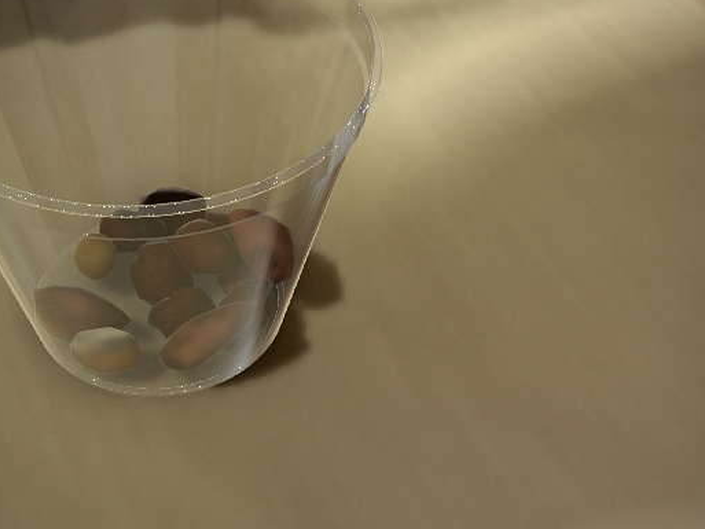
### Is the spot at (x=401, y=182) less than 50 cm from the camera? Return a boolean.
True

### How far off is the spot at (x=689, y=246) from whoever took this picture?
33.1 cm.

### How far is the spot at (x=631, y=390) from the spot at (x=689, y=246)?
4.7 cm.

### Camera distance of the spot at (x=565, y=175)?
34.7 cm.

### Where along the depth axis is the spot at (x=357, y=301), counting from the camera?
31.5 cm.

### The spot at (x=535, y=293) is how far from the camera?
31.9 cm.

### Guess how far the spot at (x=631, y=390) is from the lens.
30.0 cm.

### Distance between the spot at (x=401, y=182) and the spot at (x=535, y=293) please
4.5 cm.

